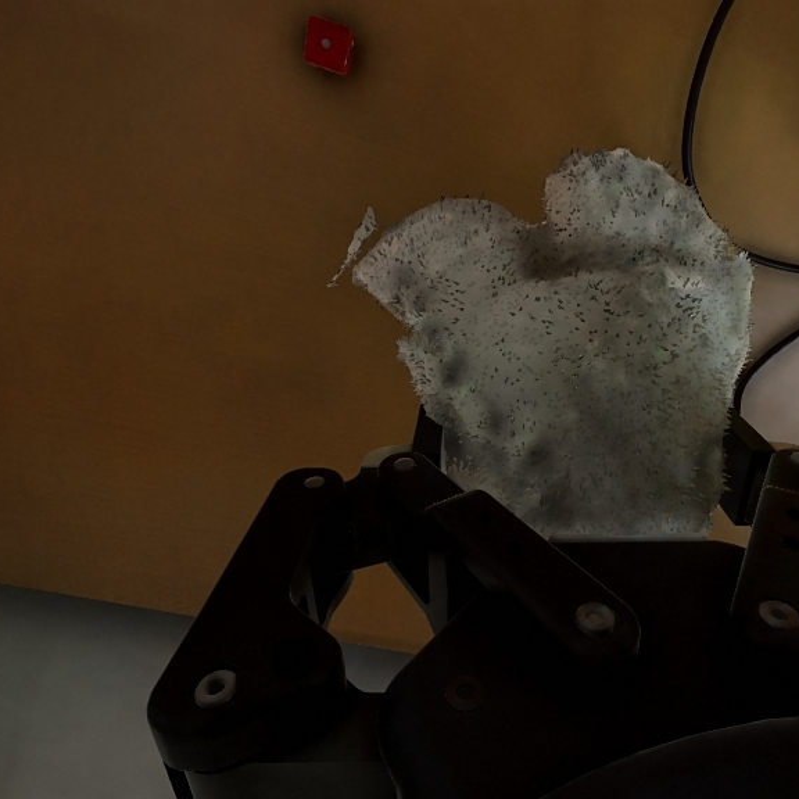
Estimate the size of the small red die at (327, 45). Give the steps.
Physical size ≈ 1.8 cm
Edges: (306, 39), (353, 53)
Apparent size = √((353 - 306)² + (53 - 39)²) = 49 px
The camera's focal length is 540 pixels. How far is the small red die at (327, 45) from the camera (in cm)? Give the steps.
Depth = focal length · physical size / apparent size = 540 · 1.8 / 49 = 19.8 cm
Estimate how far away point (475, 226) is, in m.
0.147
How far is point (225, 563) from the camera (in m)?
0.304
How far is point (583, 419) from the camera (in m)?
0.116
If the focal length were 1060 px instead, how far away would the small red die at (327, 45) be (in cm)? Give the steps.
Depth = focal length · physical size / apparent size = 1060 · 1.8 / 49 = 38.9 cm
